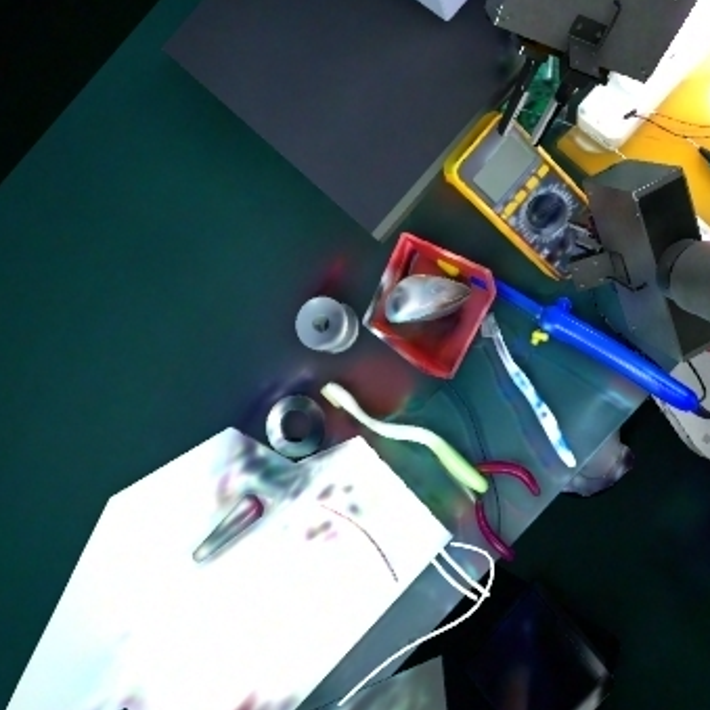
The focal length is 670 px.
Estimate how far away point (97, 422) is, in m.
0.84
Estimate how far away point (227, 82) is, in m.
0.77
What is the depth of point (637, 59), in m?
0.55
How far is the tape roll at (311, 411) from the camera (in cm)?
74.7
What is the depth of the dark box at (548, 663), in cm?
124.3
